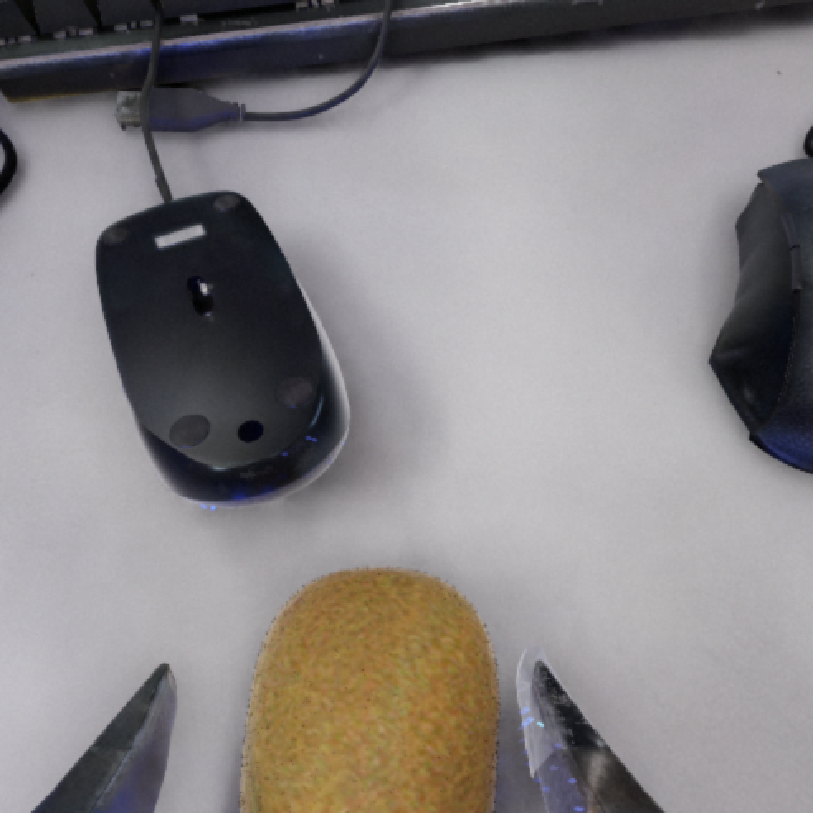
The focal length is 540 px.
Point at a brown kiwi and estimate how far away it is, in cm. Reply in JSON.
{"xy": [337, 797], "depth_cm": 8.6}
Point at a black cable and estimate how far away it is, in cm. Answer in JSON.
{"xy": [10, 152], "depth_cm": 20.5}
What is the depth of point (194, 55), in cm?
21.3
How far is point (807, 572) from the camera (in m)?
0.15
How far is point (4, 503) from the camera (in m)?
0.16
